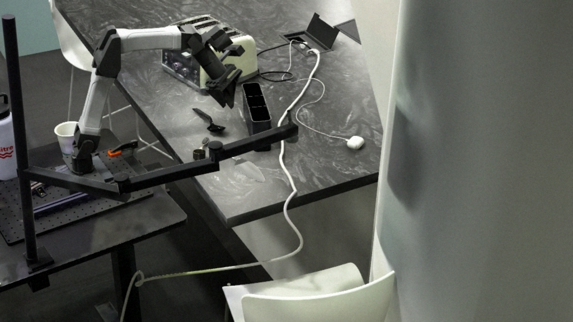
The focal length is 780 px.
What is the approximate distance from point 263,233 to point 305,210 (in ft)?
1.551

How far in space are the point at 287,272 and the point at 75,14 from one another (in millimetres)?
1418

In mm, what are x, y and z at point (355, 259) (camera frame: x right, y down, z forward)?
(238, 340, 2681)

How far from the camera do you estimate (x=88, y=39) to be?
3.118 m

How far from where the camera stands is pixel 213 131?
8.229ft

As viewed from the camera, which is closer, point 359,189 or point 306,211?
point 359,189

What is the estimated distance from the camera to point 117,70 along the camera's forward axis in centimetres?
223.1

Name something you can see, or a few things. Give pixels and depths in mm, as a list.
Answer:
- black spoon (212, 127): 2548 mm
- grey serving utensil (244, 166): 2370 mm
- black utensil holder (253, 100): 2527 mm
- outlet cover lid (328, 33): 3115 mm

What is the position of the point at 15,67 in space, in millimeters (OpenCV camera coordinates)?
(-616, -212, 1774)

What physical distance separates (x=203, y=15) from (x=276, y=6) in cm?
62.5

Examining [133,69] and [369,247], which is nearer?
[369,247]

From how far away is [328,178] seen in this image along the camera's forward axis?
2.329 meters

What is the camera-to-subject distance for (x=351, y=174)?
92.59 inches

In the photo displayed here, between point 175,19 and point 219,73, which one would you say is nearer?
point 219,73

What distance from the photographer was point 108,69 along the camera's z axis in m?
2.219

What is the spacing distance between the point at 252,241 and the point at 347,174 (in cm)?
123.6

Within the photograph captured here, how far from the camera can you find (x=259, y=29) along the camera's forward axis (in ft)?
10.640

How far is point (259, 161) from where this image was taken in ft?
7.862
